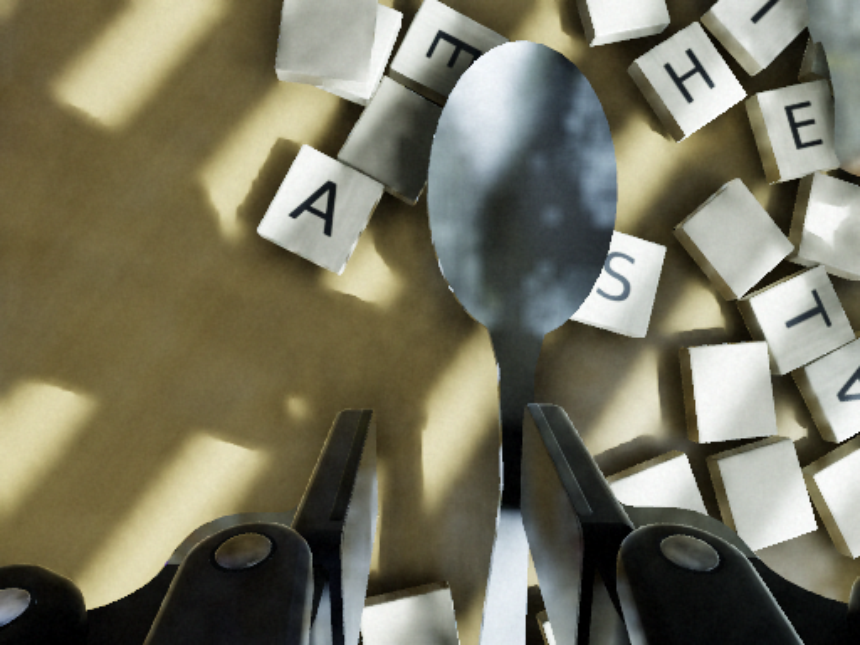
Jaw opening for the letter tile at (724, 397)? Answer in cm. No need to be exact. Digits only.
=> 2
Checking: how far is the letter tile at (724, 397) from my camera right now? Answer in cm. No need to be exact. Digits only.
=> 12
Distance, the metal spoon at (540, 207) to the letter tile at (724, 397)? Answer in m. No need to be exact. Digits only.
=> 0.06
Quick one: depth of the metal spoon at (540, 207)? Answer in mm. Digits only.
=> 117
